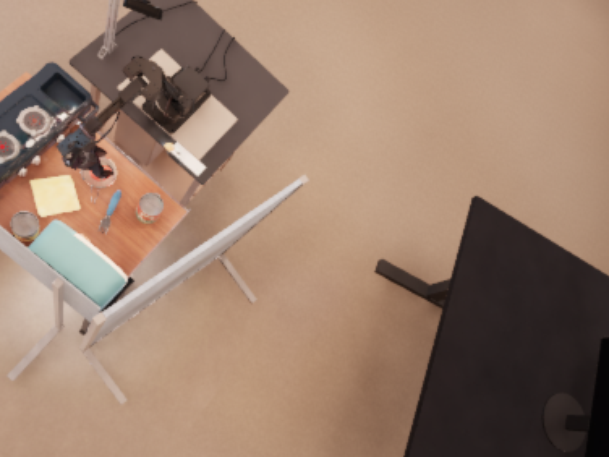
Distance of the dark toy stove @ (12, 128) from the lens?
around 1.39 meters
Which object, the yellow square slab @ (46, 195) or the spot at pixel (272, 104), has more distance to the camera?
the spot at pixel (272, 104)
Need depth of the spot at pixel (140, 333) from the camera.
around 2.09 meters
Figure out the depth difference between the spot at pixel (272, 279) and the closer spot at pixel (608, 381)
around 0.59 meters
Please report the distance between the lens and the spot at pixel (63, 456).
around 1.86 meters
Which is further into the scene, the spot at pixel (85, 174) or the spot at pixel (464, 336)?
the spot at pixel (464, 336)
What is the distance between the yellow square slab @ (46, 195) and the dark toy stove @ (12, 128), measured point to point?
around 0.19 meters
